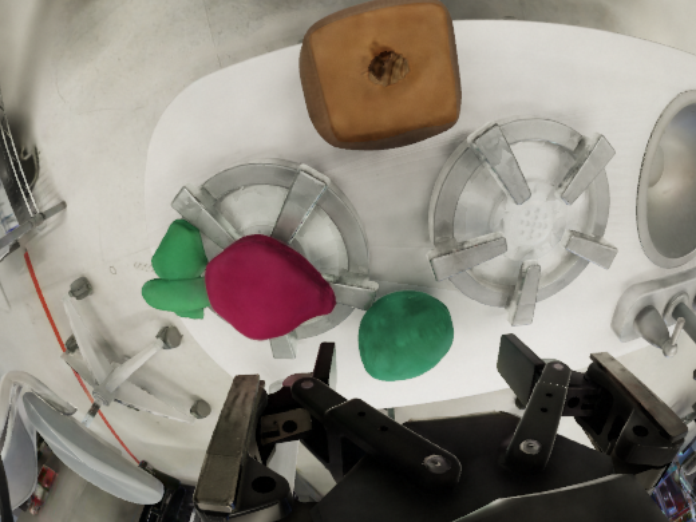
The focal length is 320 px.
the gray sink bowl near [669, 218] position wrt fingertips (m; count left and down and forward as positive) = -0.290, -0.080, 0.070
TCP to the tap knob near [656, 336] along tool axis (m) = 0.015
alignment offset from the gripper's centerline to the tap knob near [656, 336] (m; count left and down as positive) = -0.223, 0.020
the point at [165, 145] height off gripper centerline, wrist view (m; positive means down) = -0.117
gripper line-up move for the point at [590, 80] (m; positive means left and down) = -0.115, -0.161
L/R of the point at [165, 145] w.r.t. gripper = left
